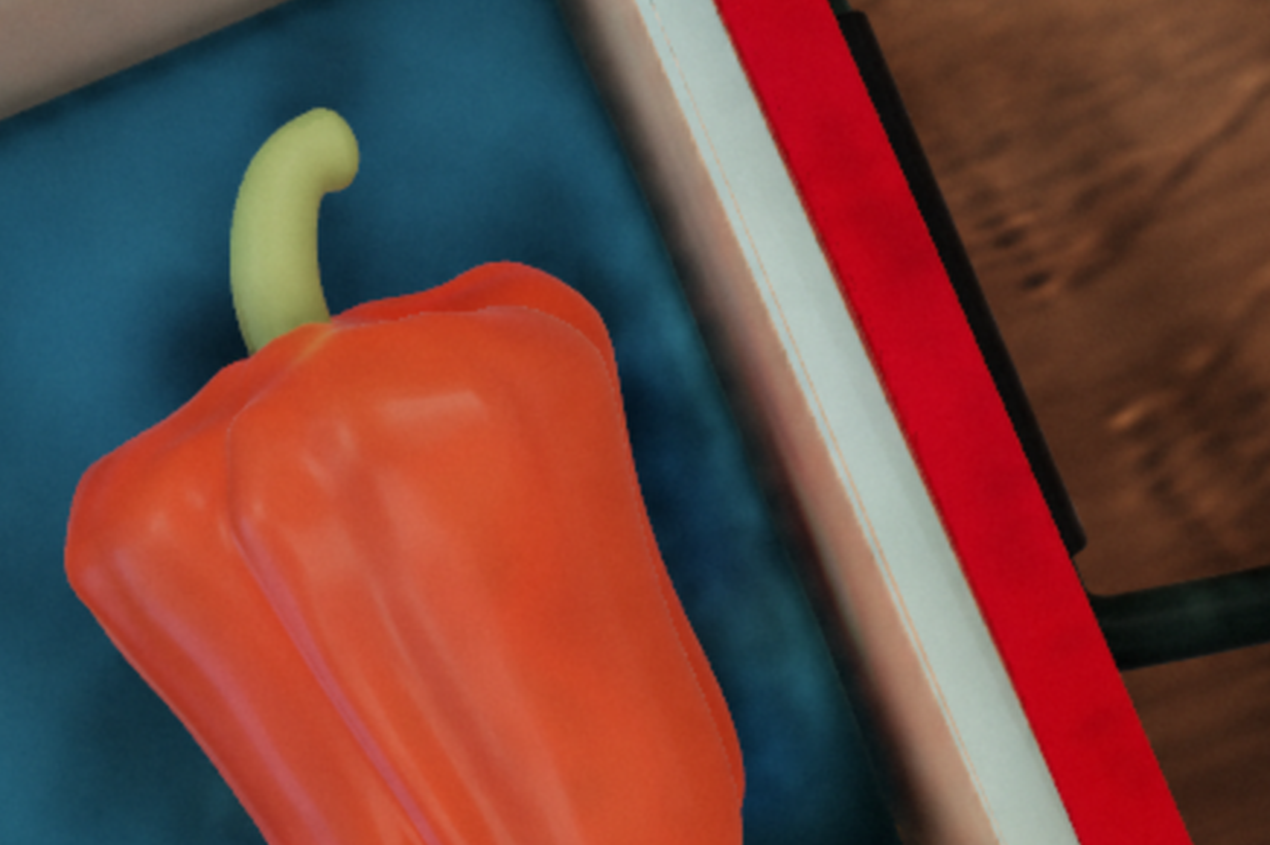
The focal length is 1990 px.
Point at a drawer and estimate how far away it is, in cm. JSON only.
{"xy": [773, 219], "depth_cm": 16.0}
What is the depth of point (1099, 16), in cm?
24.5
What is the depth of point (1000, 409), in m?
0.161
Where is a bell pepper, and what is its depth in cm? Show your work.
Pixel: (397, 578)
Opposite edges: (189, 732), (626, 426)
Size in pixels = √((626 - 189)² + (732 - 426)²) = 533 px
Actual size ≈ 4.3 cm
Depth = focal length · actual size / size in pixels = 1990 · 4.3 / 533 = 16.1 cm
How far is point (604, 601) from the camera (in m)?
0.158
